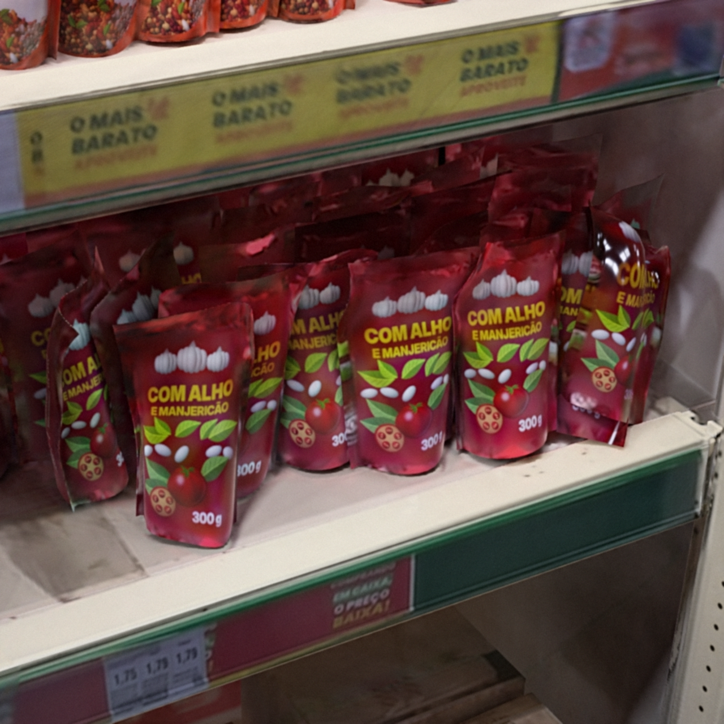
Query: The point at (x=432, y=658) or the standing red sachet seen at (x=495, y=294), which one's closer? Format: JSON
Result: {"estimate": "standing red sachet seen at (x=495, y=294)"}
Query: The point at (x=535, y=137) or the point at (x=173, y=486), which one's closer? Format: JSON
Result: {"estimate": "point at (x=173, y=486)"}
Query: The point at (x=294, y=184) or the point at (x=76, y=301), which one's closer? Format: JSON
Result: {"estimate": "point at (x=76, y=301)"}
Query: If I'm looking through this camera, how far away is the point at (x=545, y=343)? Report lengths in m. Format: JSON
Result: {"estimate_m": 1.28}
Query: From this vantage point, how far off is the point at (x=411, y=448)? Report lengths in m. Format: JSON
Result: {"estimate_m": 1.27}
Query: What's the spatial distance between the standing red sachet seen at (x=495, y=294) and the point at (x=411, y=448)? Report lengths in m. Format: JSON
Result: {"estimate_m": 0.14}
